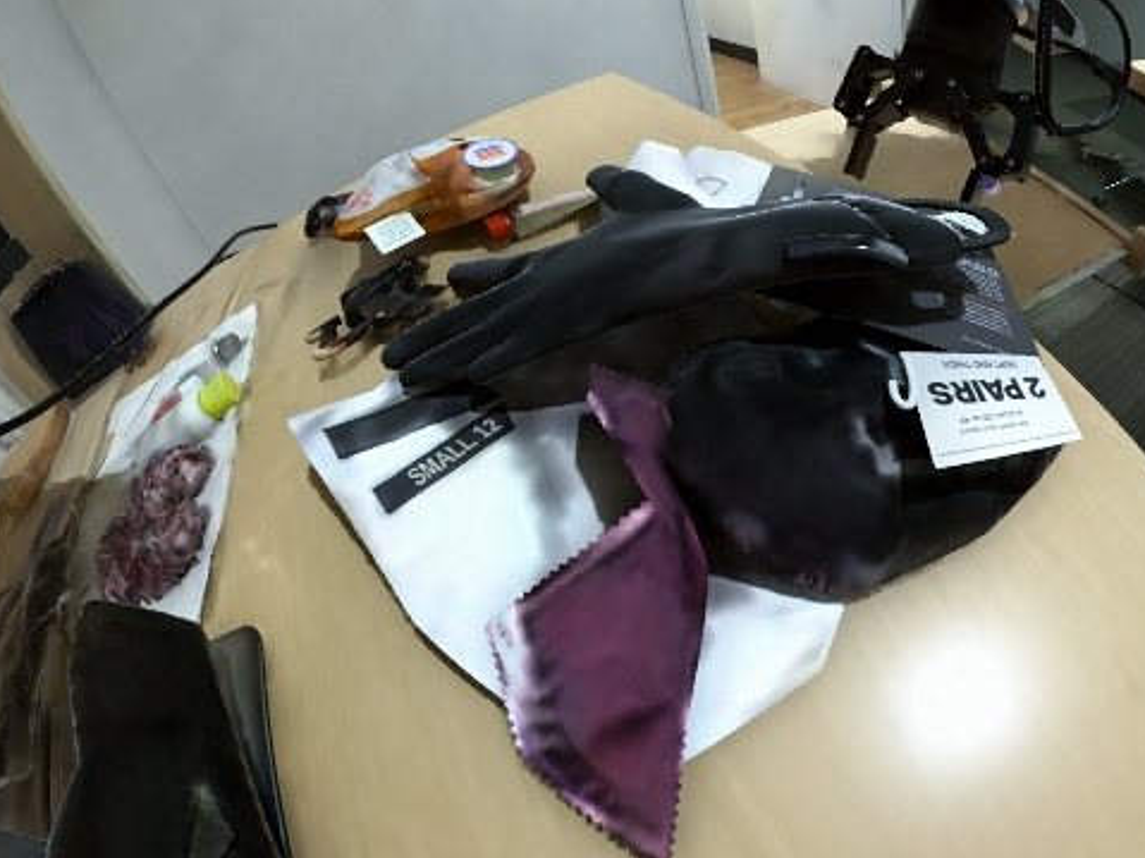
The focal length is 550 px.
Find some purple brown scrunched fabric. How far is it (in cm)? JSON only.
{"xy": [115, 570], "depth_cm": 20.9}
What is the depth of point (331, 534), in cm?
21.5
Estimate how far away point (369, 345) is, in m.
0.29
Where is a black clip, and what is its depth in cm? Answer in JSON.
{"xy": [388, 304], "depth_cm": 27.9}
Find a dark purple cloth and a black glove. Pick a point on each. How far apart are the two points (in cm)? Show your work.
Dark purple cloth: pixel (562, 675), depth ≈ 13.7 cm
Black glove: pixel (780, 244), depth ≈ 15.4 cm
Difference across the image ≈ 13.7 cm
Depth difference = 15.4 - 13.7 = 1.7 cm
Distance = √(difference across the image² + depth difference²) = √(13.7² + 1.7²) = 13.8 cm
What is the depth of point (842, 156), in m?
0.43
